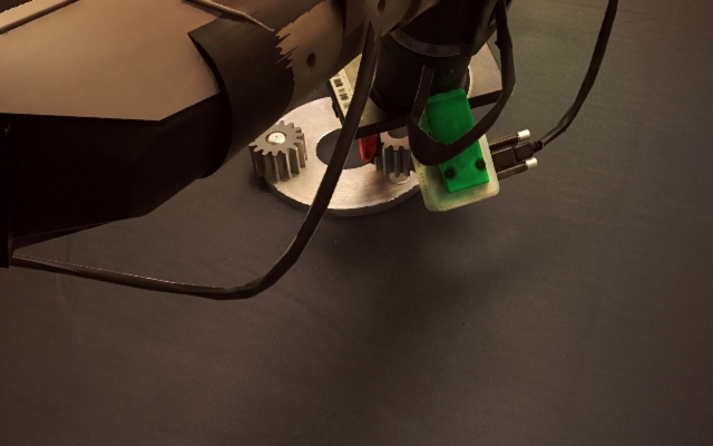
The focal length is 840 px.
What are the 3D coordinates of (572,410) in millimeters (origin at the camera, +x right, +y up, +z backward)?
(125, -109, -488)

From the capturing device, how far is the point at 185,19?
240 millimetres

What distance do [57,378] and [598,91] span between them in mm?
473

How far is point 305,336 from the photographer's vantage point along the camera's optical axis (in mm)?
537

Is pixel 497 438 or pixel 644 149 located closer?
pixel 497 438

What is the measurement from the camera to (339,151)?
0.970 feet

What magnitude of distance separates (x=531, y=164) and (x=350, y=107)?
0.781ft

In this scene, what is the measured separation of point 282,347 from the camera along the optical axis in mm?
532

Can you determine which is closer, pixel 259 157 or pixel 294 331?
pixel 294 331

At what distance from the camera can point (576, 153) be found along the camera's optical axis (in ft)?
2.117

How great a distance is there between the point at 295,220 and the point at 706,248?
11.27 inches

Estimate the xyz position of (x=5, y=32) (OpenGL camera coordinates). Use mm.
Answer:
(-87, 47, -207)

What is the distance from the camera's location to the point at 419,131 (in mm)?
462

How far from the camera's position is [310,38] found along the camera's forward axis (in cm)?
27.1

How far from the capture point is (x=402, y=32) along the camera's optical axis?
1.457 ft

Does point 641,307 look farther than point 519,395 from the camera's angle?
Yes

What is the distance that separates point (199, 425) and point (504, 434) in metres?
0.178
